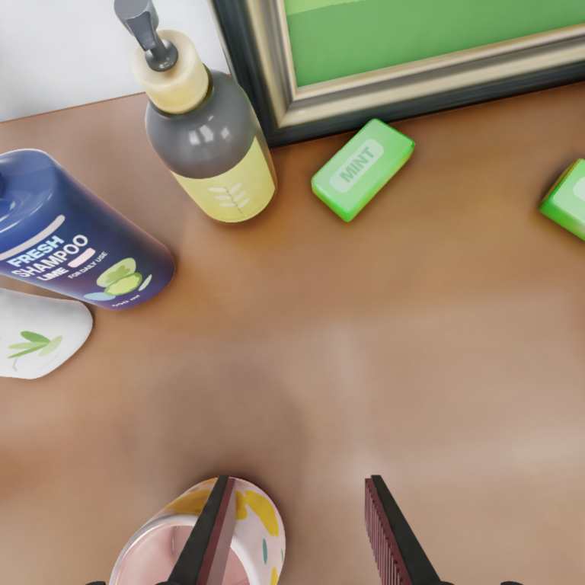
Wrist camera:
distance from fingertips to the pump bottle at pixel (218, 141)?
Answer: 209 mm
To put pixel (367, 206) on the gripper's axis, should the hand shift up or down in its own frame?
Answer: up
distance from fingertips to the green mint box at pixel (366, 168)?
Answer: 269 mm
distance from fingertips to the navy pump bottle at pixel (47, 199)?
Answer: 198 mm
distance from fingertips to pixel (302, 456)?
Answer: 159 mm
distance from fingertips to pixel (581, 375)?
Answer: 270 mm
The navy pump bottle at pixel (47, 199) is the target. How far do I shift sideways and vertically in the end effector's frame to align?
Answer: 133 mm to the left, 143 mm up
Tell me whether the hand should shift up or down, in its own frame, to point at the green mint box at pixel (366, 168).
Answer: up
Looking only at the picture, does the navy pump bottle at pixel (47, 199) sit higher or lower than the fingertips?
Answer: higher
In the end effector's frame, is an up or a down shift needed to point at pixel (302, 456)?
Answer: down
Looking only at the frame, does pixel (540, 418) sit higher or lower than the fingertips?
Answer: higher
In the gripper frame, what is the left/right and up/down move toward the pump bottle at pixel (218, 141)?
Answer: 50 mm to the left, 187 mm up
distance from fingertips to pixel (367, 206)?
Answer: 262 mm
